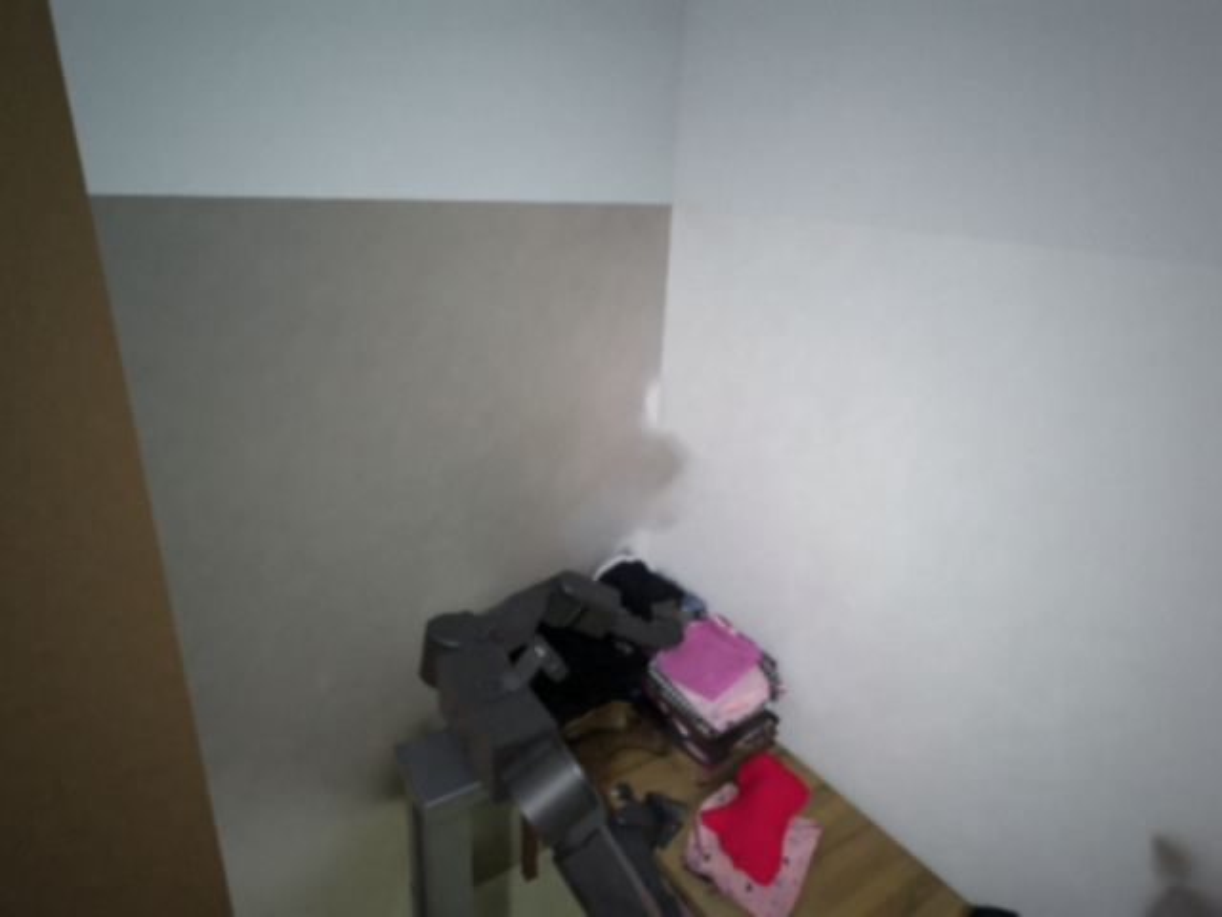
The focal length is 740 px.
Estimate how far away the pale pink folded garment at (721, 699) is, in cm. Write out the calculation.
Physical span ≈ 20.8 cm
Edge pixels: (691, 706), (770, 690)
Span in the image = √((770 - 691)² + (706 - 690)²) = 81 px
Depth = focal length · physical span / span in the image = 740 · 20.8 / 81 = 190.0 cm
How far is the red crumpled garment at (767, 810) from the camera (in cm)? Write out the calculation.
Physical span ≈ 23.3 cm
Edge pixels: (727, 856), (798, 776)
Span in the image = √((798 - 727)² + (856 - 776)²) = 107 px
Depth = focal length · physical span / span in the image = 740 · 23.3 / 107 = 161.1 cm
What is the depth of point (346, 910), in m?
2.139
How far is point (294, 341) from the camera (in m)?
1.562
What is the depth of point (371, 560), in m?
1.825
